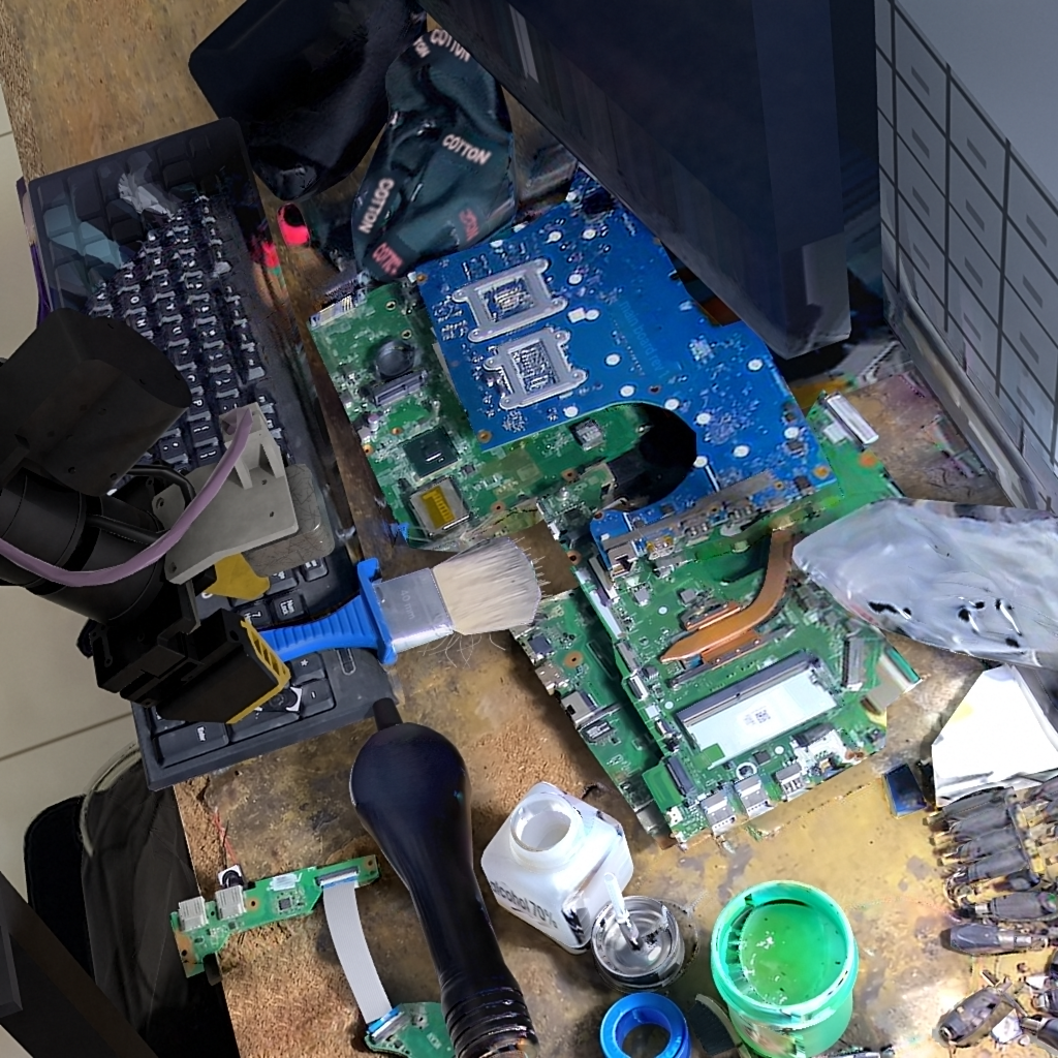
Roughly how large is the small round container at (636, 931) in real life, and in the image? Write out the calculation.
True size ≈ 4.5 cm
Edges: (626, 992), (648, 897)
Size in pixels = √((648 - 626)² + (992 - 897)²) = 98 px
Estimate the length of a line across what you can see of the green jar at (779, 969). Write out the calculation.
True size ≈ 6.4 cm
Edges: (712, 969), (857, 969)
Size in pixels = 857 - 712 = 145 px
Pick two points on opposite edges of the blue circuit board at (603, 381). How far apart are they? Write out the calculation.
True size ≈ 14.9 cm
Edges: (481, 448), (715, 320)
Size in pixels = √((715 - 481)² + (448 - 320)²) = 267 px
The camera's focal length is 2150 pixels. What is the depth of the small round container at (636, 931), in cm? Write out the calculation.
Distance from the camera = focal length · true size / size in pixels = 2150 · 4.5 / 98 = 98.7 cm
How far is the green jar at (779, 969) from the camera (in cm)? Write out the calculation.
Distance from the camera = focal length · true size / size in pixels = 2150 · 6.4 / 145 = 94.9 cm
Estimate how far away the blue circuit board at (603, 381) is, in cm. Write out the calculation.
Distance from the camera = focal length · true size / size in pixels = 2150 · 14.9 / 267 = 120.0 cm
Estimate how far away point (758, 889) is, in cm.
96.3
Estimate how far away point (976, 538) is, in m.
1.046
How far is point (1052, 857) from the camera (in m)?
1.013
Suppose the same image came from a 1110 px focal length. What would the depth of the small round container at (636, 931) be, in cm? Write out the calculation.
Distance from the camera = focal length · true size / size in pixels = 1110 · 4.5 / 98 = 51.0 cm
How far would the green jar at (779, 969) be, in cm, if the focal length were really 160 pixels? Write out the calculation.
Distance from the camera = focal length · true size / size in pixels = 160 · 6.4 / 145 = 7.1 cm
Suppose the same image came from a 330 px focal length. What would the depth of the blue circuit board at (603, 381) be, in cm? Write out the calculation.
Distance from the camera = focal length · true size / size in pixels = 330 · 14.9 / 267 = 18.4 cm
